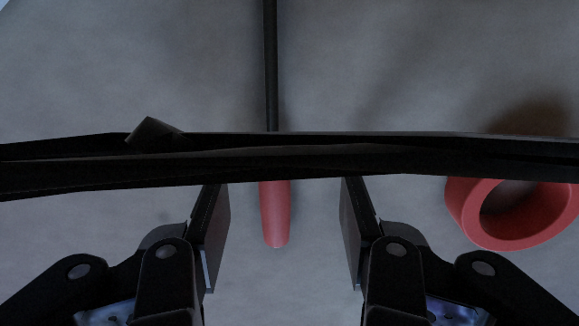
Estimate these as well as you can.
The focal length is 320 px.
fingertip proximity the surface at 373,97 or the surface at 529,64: the surface at 373,97
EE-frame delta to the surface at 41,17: 83 millimetres to the left, 62 millimetres up, 15 millimetres forward
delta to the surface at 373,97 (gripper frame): 34 millimetres to the right, 33 millimetres up, 16 millimetres forward
